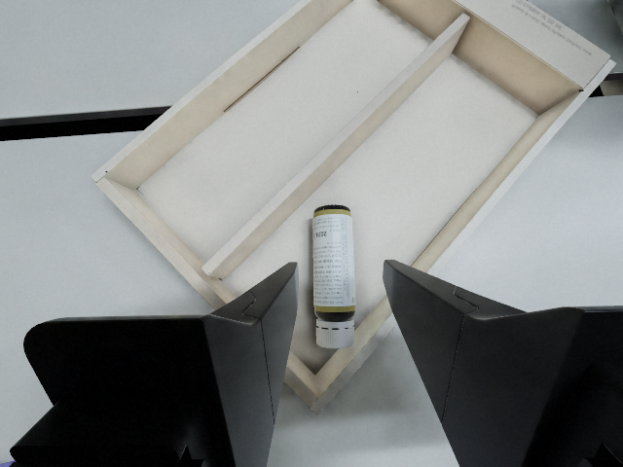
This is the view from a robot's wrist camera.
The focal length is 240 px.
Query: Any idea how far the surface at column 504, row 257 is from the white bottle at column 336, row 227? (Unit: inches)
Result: 5 inches
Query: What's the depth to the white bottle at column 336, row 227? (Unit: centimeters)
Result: 14 centimeters
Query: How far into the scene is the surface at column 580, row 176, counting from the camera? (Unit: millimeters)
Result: 173 millimeters
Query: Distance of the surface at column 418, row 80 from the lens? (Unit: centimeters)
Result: 17 centimeters
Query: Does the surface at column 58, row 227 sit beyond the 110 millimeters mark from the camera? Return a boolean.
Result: true
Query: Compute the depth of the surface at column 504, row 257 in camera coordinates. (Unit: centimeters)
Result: 16 centimeters
